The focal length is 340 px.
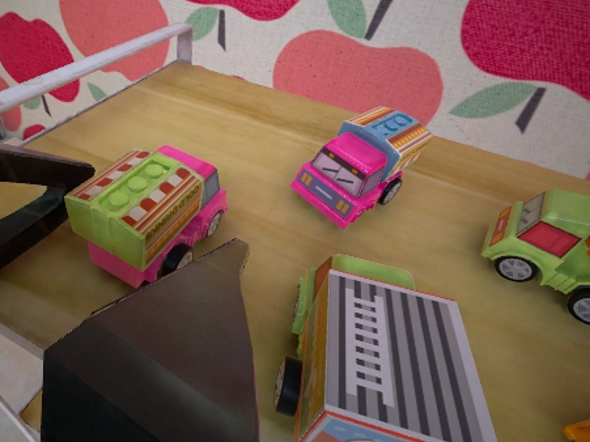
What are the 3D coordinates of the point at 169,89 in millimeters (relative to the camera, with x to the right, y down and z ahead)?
(-79, -81, 195)

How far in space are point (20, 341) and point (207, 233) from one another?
0.063 metres

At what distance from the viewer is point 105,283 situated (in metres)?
0.097

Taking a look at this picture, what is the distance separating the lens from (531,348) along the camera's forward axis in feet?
0.415

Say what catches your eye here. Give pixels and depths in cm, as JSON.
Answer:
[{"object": "toy truck", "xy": [389, 408], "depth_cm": 6.0}]

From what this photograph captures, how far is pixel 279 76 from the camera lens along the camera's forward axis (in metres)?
0.426

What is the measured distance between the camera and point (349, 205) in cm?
13.4

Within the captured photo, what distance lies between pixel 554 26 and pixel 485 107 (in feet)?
0.262

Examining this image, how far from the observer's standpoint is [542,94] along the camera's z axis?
384 millimetres

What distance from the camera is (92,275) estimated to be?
0.097m

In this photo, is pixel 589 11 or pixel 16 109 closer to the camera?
pixel 589 11

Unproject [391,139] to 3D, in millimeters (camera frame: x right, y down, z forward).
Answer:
(33, -31, 136)

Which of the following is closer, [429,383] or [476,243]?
[429,383]

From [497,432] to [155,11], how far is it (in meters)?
0.504

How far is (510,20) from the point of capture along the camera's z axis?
1.158 feet

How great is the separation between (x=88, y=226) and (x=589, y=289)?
0.156 meters

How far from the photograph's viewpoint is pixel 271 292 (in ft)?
0.370

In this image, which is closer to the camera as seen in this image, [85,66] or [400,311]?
[400,311]
